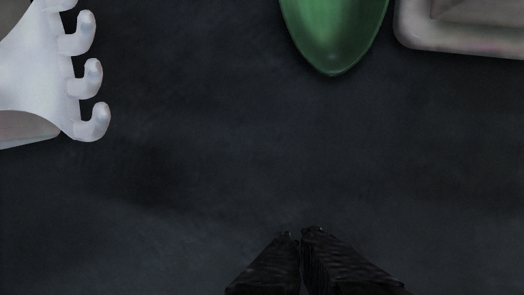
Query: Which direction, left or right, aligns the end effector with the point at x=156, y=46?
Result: left
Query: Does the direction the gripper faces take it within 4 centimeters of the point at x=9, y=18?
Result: no
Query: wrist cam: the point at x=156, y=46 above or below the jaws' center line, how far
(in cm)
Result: 3.1 centimeters up
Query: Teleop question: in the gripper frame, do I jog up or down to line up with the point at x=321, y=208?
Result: down
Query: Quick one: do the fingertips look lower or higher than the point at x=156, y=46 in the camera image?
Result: lower
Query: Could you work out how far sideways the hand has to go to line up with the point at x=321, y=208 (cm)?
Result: 1.0 centimeters right
